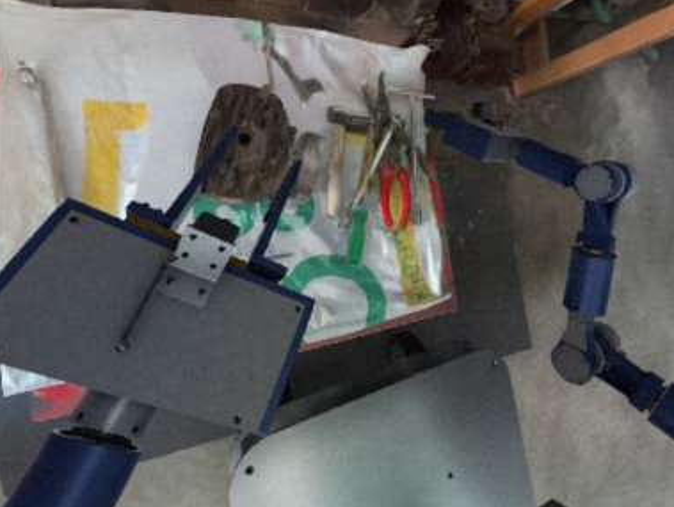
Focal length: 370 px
what depth is point (x=610, y=372) at
I need it in centimetres. A rough figure will do. Digits only.
54
If I'm looking through this camera, how far away is point (x=278, y=267) in centimetres? A rough figure will do. Digits only.
27
How far away from the viewer does point (x=79, y=454) sit in centimetres? A rough figure will do. Digits only.
21
What is the Euclidean distance between point (x=208, y=417) and point (x=507, y=153) in centimetres? A rough figure will do. Digits only.
51
Out of point (x=208, y=417) and point (x=299, y=185), which one is the farther away?
point (x=299, y=185)
Say the depth of point (x=452, y=22). I need it in centimetres. A rough figure will do. Digits only.
72
Depth reading at point (x=507, y=153) in centimetres? A rough figure will do. Digits only.
52
need distance point (x=278, y=267) to point (x=79, y=454)
I need it in centimetres. A rough figure will do. Digits only.
13
